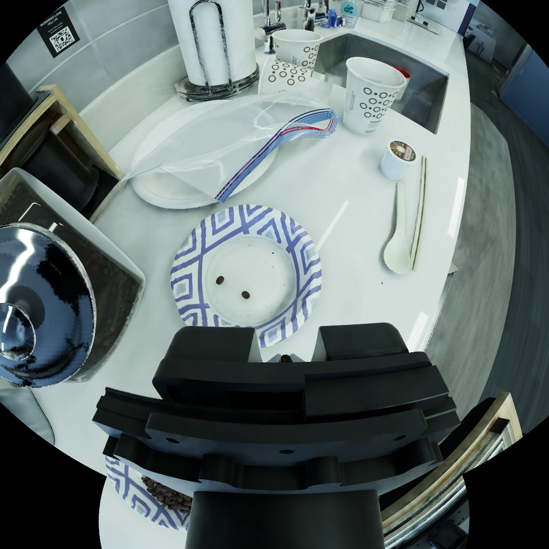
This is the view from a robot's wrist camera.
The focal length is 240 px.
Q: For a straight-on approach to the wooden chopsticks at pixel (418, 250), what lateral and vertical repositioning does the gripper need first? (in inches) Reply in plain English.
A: Move 6.9 inches right and 1.0 inches up.
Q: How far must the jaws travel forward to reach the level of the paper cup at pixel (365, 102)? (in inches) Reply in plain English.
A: 9.2 inches forward.
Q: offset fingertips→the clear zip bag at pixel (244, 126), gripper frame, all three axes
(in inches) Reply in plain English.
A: The clear zip bag at pixel (244, 126) is 1.7 inches left, 6.2 inches up and 6.2 inches forward.
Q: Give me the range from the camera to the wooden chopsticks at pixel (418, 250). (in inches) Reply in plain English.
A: The depth is 10.4 inches.
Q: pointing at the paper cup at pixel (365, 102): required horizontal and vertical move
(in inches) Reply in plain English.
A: Move the gripper 4.5 inches right and 8.4 inches up.
